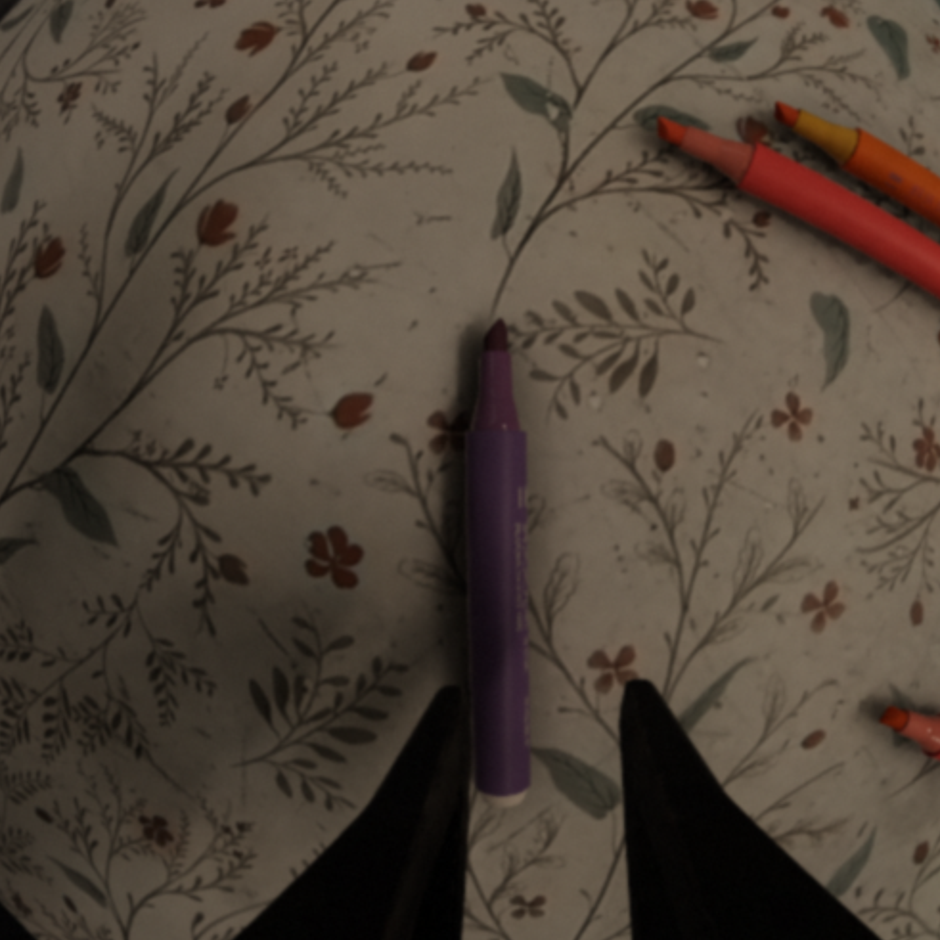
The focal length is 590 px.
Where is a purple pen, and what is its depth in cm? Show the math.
Location: (504, 743)
Opposite edges: (467, 563), (527, 562)
Size in pixels = √((527 − 467)² + (563 − 562)²) = 60 px
Physical size ≈ 1.4 cm
Depth = focal length × physical size / size in pixels = 590 × 1.4 / 60 = 13.8 cm
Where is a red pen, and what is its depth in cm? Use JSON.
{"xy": [895, 244], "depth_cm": 13.8}
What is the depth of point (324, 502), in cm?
14.9
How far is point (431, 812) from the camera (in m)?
0.059
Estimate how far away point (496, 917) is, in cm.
14.2
